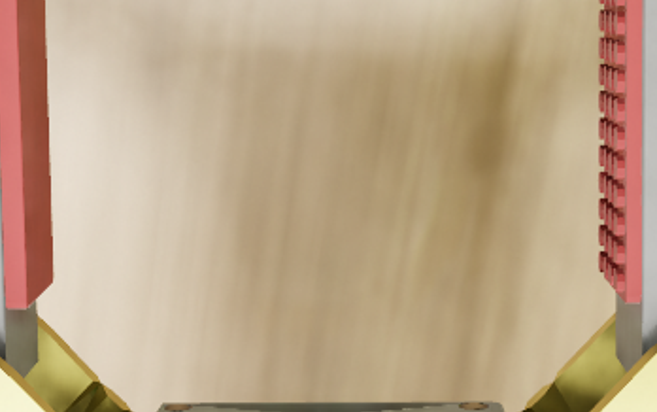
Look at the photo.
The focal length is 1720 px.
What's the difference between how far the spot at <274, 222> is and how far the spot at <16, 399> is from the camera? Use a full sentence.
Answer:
The depth of the spot at <274, 222> minus the depth of the spot at <16, 399> comes out to 5.1 inches.
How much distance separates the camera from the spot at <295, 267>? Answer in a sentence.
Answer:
The estimated depth of the spot at <295, 267> from the camera is 14.5 inches.
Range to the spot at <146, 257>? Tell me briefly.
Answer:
The spot at <146, 257> sits 14.4 inches from the camera.
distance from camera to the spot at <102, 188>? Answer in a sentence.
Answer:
Measured from the camera, the spot at <102, 188> is 14.1 inches away.
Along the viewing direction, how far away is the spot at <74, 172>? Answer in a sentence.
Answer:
The range from the camera to the spot at <74, 172> is 14.1 inches.
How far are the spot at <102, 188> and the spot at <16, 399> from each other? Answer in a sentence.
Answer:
The segment joining the spot at <102, 188> and the spot at <16, 399> has a length of 5.1 inches.
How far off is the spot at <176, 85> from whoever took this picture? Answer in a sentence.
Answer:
Seen from the camera, the spot at <176, 85> lies at a depth of 13.7 inches.
